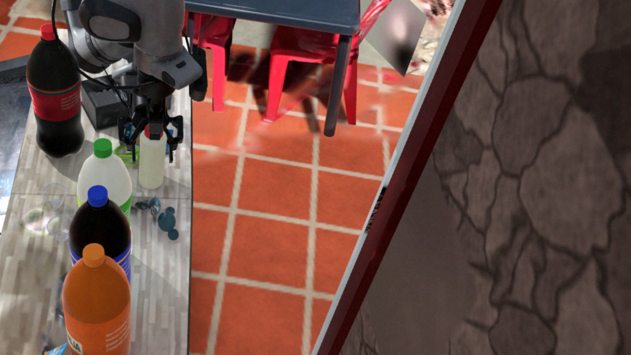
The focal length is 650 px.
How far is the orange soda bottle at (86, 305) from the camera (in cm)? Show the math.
Physical span ≈ 10.1 cm
Edge pixels: (62, 305), (130, 305)
Span in the image = 130 − 62 = 68 px
Distance from the camera = focal length × physical span / span in the image = 650 × 10.1 / 68 = 96.5 cm
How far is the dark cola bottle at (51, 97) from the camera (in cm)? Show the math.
Physical span ≈ 9.7 cm
Edge pixels: (32, 100), (80, 93)
Span in the image = √((80 − 32)² + (100 − 93)²) = 49 px
Distance from the camera = focal length × physical span / span in the image = 650 × 9.7 / 49 = 128.7 cm
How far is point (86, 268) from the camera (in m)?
0.935
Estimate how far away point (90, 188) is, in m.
1.007
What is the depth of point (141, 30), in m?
1.126
